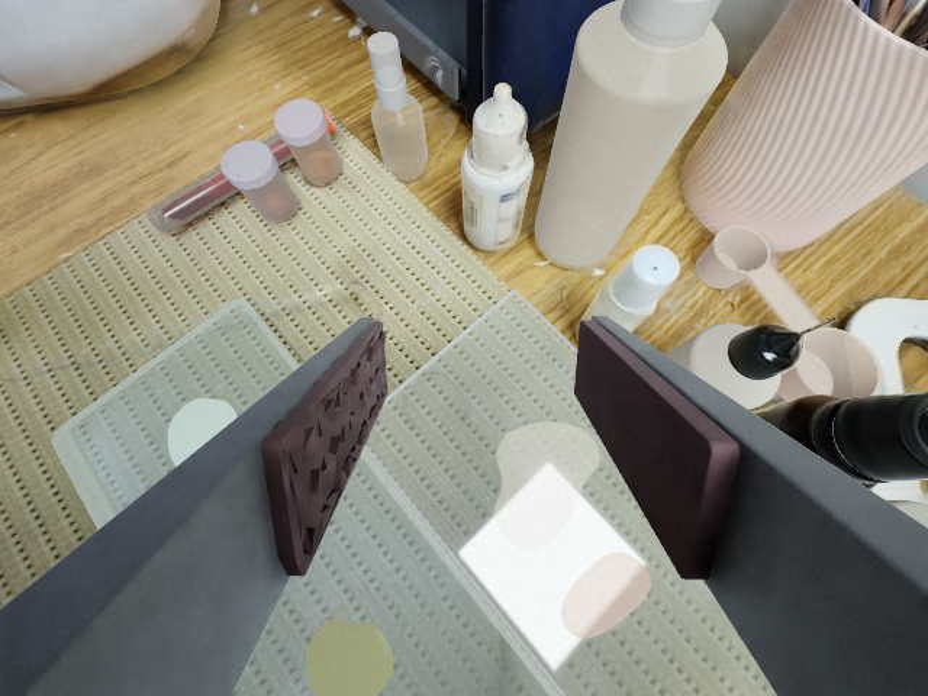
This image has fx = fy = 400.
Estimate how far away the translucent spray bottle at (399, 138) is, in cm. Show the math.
Real size ≈ 2.4 cm
Endpoints: (377, 142), (424, 135)
Size in the image = √((424 − 377)² + (142 − 135)²) = 48 px
Depth = focal length × real size ÷ size in the image = 400 × 2.4 ÷ 48 = 20.0 cm
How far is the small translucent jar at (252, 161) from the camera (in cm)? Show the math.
Real size ≈ 2.3 cm
Endpoints: (232, 182), (268, 146)
Size in the image = √((268 − 232)² + (182 − 146)²) = 51 px
Depth = focal length × real size ÷ size in the image = 400 × 2.3 ÷ 51 = 18.0 cm
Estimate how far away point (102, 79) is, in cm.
22.1
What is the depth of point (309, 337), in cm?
18.7
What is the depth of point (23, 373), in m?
0.184
